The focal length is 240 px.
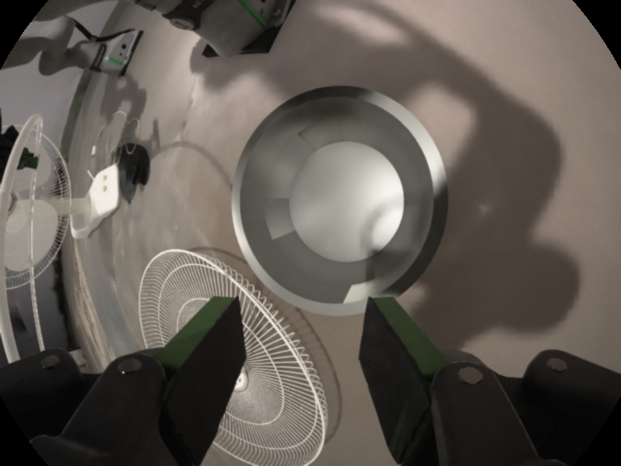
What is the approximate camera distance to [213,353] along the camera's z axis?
4.8 cm

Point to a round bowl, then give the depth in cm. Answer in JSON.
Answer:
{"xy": [369, 213], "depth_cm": 25.5}

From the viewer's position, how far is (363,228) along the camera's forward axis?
0.260 metres

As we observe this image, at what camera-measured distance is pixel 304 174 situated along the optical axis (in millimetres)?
287

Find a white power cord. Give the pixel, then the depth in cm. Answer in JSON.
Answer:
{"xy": [95, 152], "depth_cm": 72.8}

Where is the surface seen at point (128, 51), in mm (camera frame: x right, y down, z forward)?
(-714, -714, 562)

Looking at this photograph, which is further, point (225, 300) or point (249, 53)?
point (249, 53)

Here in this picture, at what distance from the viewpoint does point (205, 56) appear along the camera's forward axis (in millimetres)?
355

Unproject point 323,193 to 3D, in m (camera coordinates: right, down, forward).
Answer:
(0.015, -0.045, 0.277)

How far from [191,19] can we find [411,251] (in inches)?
16.19

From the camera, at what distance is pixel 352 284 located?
9.68 inches

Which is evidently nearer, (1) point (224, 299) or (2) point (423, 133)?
(1) point (224, 299)

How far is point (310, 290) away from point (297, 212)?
9.9 cm

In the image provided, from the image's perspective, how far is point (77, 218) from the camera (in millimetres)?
649

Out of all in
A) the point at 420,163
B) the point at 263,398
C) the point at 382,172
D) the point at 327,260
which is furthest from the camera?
the point at 263,398

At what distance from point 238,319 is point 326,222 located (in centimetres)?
21.8

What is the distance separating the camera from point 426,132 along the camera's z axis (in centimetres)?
16.9

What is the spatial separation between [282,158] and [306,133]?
42 mm

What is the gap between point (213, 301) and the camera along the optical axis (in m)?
0.067
